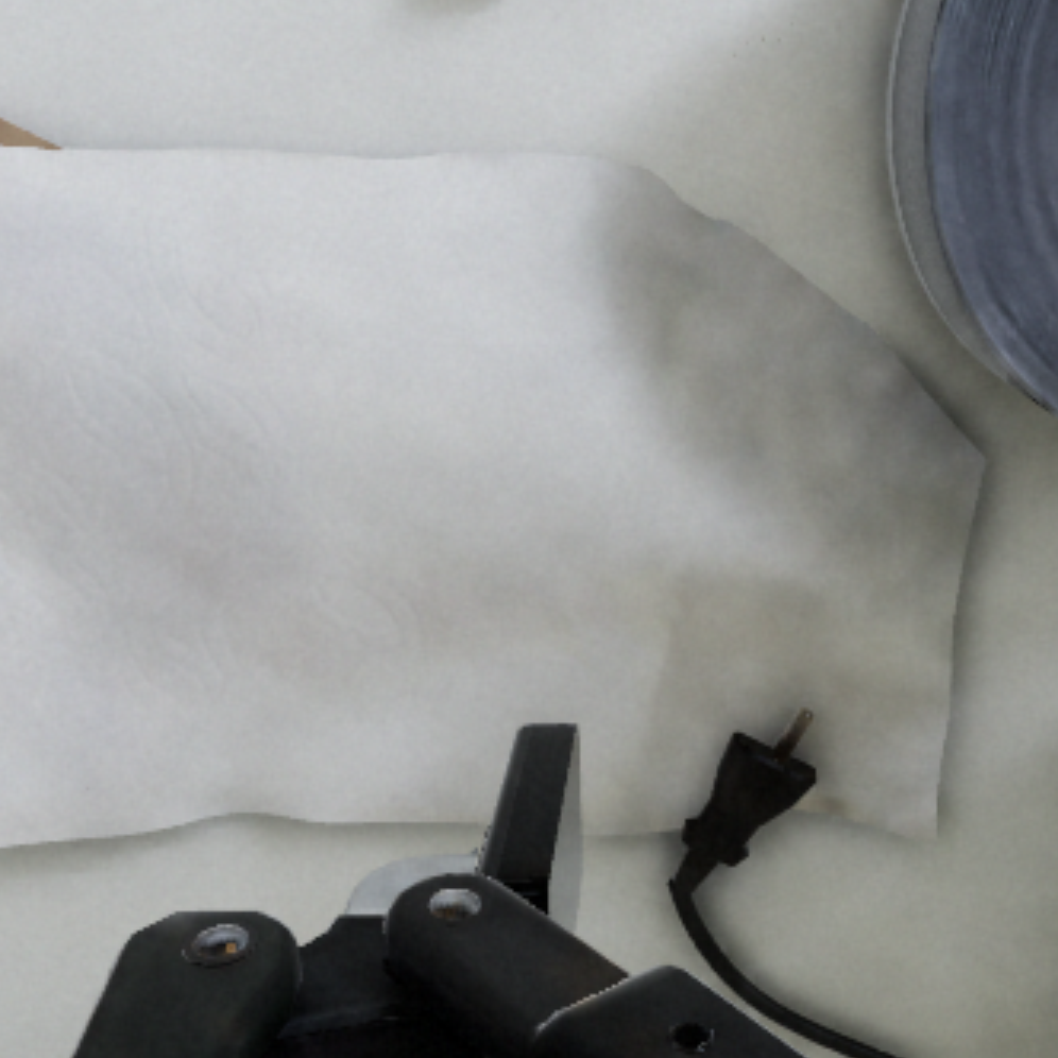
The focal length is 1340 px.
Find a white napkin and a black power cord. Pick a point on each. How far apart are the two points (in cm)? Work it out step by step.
White napkin: at (339, 358), depth ≈ 31.7 cm
Black power cord: at (744, 804), depth ≈ 36.1 cm
Offset in the image plane ≈ 14.7 cm
Depth offset = 36.1 - 31.7 = 4.4 cm
Total distance = √(offset in the image plane² + depth offset²) = √(14.7² + 4.4²) = 15.3 cm
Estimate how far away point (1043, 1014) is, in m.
0.411
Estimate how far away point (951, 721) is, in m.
0.372
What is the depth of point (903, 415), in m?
0.330
